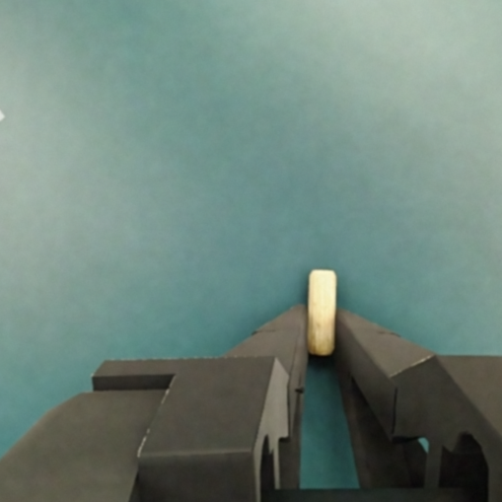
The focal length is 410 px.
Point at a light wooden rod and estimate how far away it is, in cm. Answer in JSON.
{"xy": [325, 291], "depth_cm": 12.2}
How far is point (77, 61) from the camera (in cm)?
14.0
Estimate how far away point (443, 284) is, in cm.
13.0
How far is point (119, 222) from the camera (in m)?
0.132
